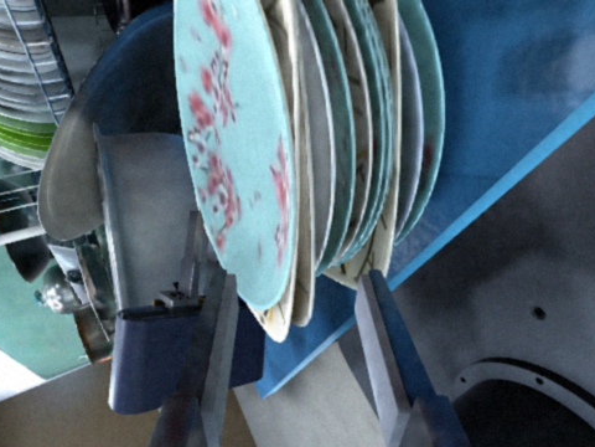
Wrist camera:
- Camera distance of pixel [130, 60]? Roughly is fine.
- I'd estimate 0.58 m.
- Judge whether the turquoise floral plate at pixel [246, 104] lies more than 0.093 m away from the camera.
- yes
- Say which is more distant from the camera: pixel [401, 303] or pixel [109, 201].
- Pixel [401, 303], I'd say.
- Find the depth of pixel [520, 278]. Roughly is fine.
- Roughly 0.33 m.
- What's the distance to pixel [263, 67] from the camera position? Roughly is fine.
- That's 0.19 m.
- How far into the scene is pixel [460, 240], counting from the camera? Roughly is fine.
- About 0.37 m.
